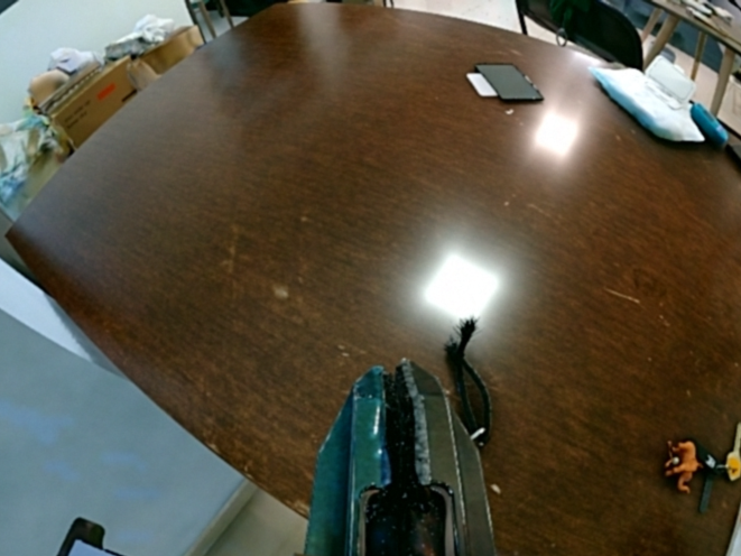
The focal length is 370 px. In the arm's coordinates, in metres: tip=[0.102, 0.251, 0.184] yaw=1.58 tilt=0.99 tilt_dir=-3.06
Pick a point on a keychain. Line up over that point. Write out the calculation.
Keychain: at (688, 460)
Going straight down, the gripper lands at: (395, 428)
Gap right in the image ≈ 0.220 m
Gap up in the image ≈ -0.033 m
Image right, in the arm's axes = (cos(yaw), sin(yaw)) = (cos(1.58), sin(1.58)) = (-0.009, 1.000)
Image up, in the arm's axes = (-sin(yaw), cos(yaw)) = (-1.000, -0.009)
Move = gap right × image right + gap up × image up = 0.220 × (-0.009, 1.000) + (-0.033) × (-1.000, -0.009) = (0.031, 0.220) m
New position = tip + move = (0.102, 0.251) + (0.031, 0.220) = (0.133, 0.471) m
Distance to move = √(0.031² + 0.220²) = 0.222 m
Lined up to begin with (within 0.02 m)? 0.222 ≥ 0.02, so no
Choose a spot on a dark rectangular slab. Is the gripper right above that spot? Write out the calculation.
Dark rectangular slab: at (515, 90)
Going straight down, the gripper lands at: (395, 428)
Gap right in the image ≈ 0.145 m
Gap up in the image ≈ 0.399 m
Image right, in the arm's axes = (cos(yaw), sin(yaw)) = (cos(1.58), sin(1.58)) = (-0.009, 1.000)
Image up, in the arm's axes = (-sin(yaw), cos(yaw)) = (-1.000, -0.009)
Move = gap right × image right + gap up × image up = 0.145 × (-0.009, 1.000) + 0.399 × (-1.000, -0.009) = (-0.400, 0.141) m
New position = tip + move = (0.102, 0.251) + (-0.400, 0.141) = (-0.298, 0.392) m
Distance to move = √((-0.400)² + 0.141²) = 0.424 m
Lined up (within 0.02 m)? 0.424 ≥ 0.02, so no
